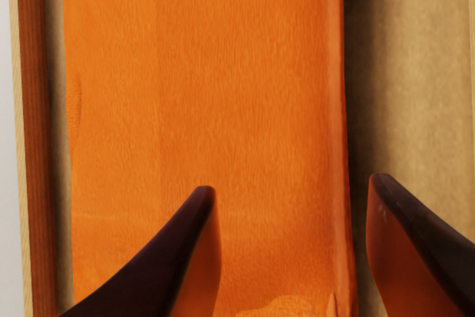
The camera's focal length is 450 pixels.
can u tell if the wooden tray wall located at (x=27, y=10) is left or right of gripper left
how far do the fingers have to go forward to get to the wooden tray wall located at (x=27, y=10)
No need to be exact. about 17 cm
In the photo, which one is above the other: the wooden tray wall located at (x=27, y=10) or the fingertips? the wooden tray wall located at (x=27, y=10)
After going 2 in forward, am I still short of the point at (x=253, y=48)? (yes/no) yes
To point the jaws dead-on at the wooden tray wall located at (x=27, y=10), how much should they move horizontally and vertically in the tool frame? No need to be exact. left 15 cm; up 2 cm
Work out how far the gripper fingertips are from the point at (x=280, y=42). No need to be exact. about 7 cm
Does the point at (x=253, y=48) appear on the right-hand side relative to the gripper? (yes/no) no
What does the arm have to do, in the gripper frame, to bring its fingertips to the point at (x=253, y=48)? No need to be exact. left 1 cm; up 2 cm; forward 7 cm
